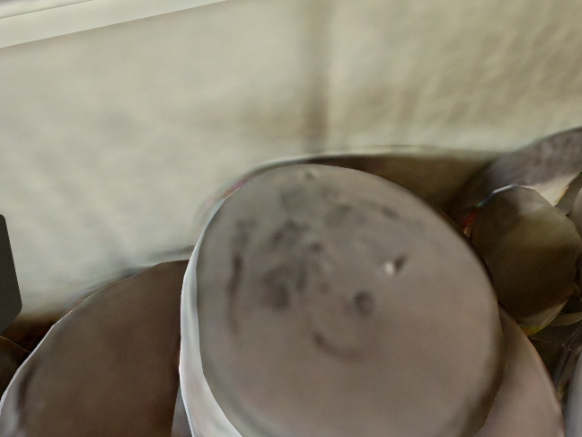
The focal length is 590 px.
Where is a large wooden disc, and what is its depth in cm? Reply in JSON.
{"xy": [350, 354], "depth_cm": 10.4}
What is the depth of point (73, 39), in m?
0.08
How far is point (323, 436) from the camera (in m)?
0.09
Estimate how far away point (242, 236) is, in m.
0.11
